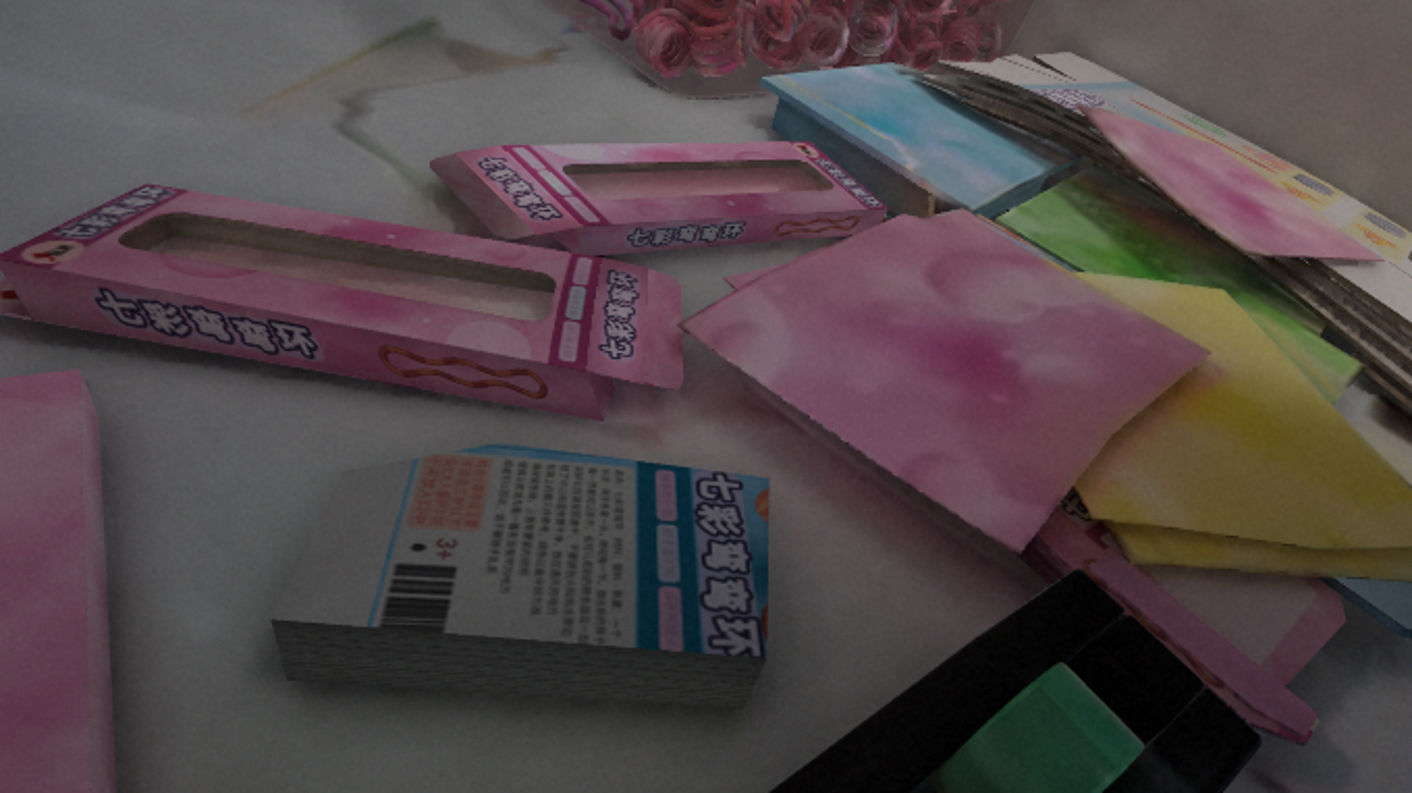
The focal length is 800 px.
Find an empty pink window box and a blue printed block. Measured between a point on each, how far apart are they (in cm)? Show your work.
Empty pink window box: at (389, 318), depth ≈ 27.3 cm
Blue printed block: at (673, 576), depth ≈ 21.7 cm
Difference in the image plane ≈ 12.9 cm
Depth difference = 27.3 − 21.7 = 5.6 cm
Distance = √(difference in the image plane² + depth difference²) = √(12.9² + 5.6²) = 14.1 cm
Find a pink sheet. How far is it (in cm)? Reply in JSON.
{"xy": [947, 360], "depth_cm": 32.4}
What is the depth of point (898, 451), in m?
0.279
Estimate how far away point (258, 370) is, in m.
0.270
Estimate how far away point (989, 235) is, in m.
0.412
